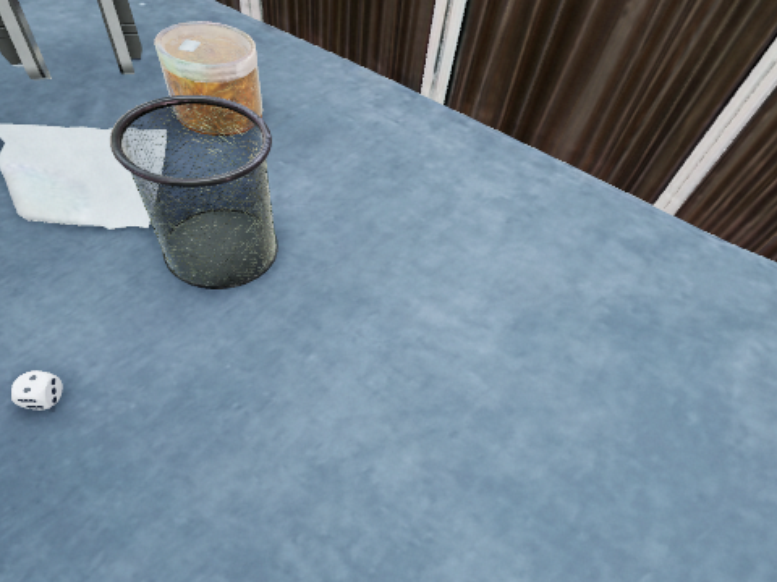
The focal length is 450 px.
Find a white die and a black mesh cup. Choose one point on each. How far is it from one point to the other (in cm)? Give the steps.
White die: pixel (31, 385), depth ≈ 24.8 cm
Black mesh cup: pixel (201, 164), depth ≈ 32.7 cm
Difference in the image plane ≈ 16.0 cm
Depth difference = 32.7 - 24.8 = 7.9 cm
Straight-line distance = √(difference in the image plane² + depth difference²) = √(16.0² + 7.9²) = 17.8 cm
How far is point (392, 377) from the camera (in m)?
0.307
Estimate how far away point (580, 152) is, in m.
0.790
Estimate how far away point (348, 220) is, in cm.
38.7
